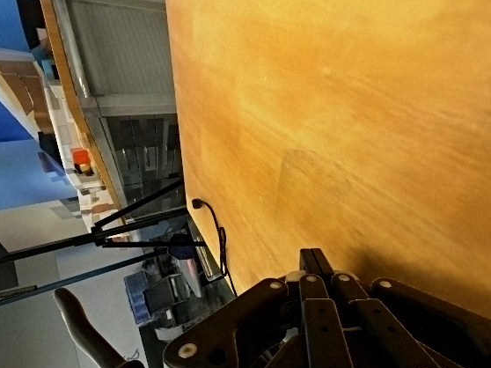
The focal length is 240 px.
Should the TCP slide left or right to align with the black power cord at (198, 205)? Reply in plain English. Compared with the jaws, the black power cord is off to the left.
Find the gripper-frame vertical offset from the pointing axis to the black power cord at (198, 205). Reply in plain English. The TCP, moving up or down in the gripper frame to center on the black power cord at (198, 205), needs to go 49mm down.
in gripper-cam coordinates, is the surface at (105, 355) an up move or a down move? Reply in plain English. For the jaws to point directly at the surface at (105, 355), the camera frame direction is down.
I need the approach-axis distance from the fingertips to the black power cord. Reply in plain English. For the fingertips to be even with the black power cord, the arm must advance 356mm.
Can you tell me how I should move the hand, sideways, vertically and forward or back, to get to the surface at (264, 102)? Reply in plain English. Along the gripper's own axes, the surface at (264, 102) is offset from the fingertips by 29mm to the left, 116mm up and 109mm forward.
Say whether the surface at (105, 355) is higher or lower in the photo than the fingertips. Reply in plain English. In the photo, the surface at (105, 355) appears lower than the fingertips.
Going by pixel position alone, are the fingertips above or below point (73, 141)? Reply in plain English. The fingertips appear below point (73, 141) in the photo.
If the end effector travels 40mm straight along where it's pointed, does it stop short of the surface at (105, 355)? No
